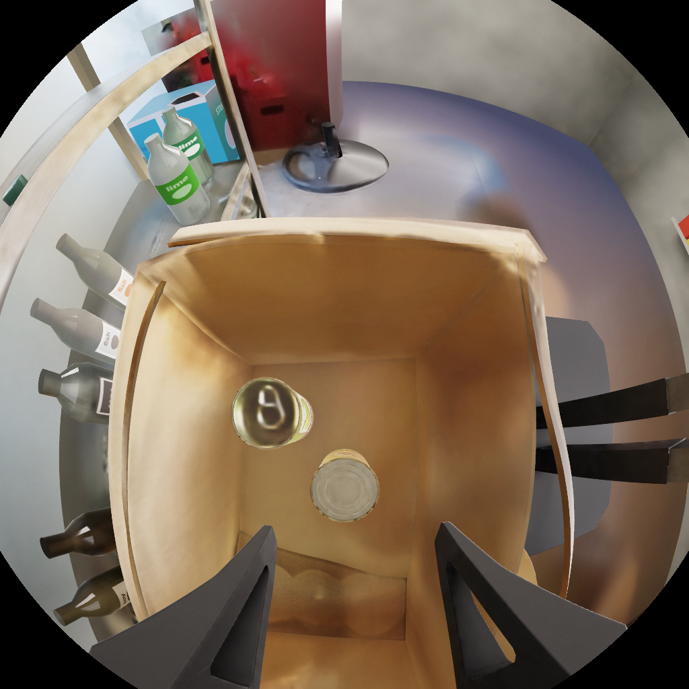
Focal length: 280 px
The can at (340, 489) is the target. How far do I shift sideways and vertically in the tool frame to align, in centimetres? 1 centimetre left and 7 centimetres down
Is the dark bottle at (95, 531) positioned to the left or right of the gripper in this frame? left
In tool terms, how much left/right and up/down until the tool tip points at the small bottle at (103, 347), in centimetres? 34 centimetres left, 1 centimetre up
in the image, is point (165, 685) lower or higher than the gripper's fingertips lower
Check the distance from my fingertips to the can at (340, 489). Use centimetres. roughly 12 centimetres
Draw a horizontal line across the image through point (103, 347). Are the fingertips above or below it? below
